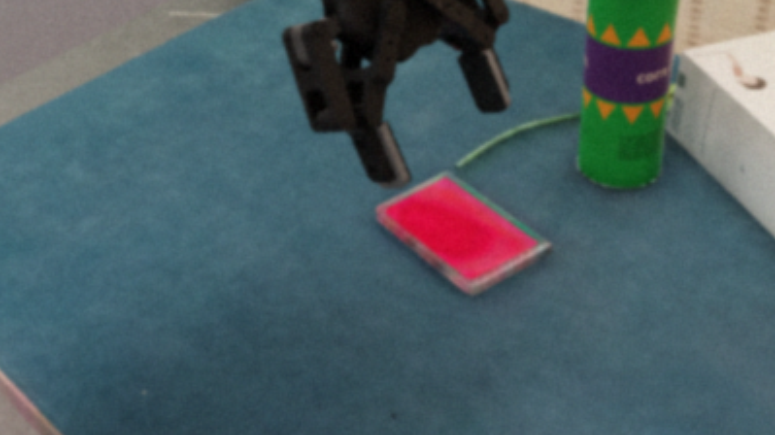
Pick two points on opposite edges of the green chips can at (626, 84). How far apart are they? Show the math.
Real size ≈ 6.9 cm
Opposite edges: (583, 82), (669, 87)
Size in the image = √((669 − 583)² + (87 − 82)²) = 86 px
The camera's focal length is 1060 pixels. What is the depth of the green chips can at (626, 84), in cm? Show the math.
Distance = focal length × real size / size in the image = 1060 × 6.9 / 86 = 85.0 cm
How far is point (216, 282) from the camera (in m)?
0.88
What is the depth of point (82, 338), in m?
0.83
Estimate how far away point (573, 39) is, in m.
1.16
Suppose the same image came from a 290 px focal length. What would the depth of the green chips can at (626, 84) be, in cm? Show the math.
Distance = focal length × real size / size in the image = 290 × 6.9 / 86 = 23.3 cm
